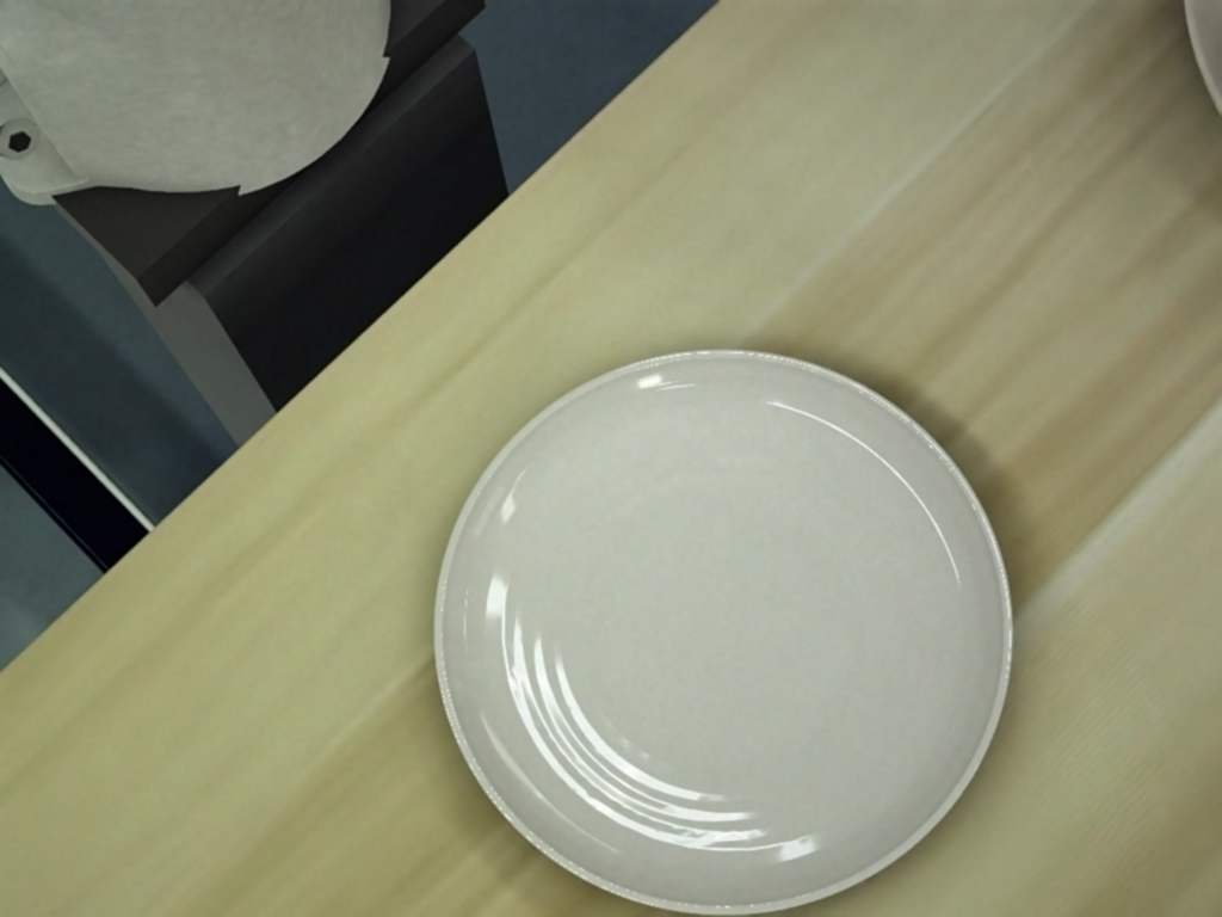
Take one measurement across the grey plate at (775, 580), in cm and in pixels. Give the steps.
Physical size ≈ 19.3 cm
Edge pixels: (434, 632), (1013, 632)
Size in the image = 1013 - 434 = 579 px
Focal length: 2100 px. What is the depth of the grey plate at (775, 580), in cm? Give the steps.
Depth = focal length × physical size / size in the image = 2100 × 19.3 / 579 = 70.0 cm
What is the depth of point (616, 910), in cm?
69.8
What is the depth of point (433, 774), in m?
0.71
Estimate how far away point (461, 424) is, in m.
0.75
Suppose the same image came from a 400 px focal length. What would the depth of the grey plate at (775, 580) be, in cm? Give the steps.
Depth = focal length × physical size / size in the image = 400 × 19.3 / 579 = 13.3 cm
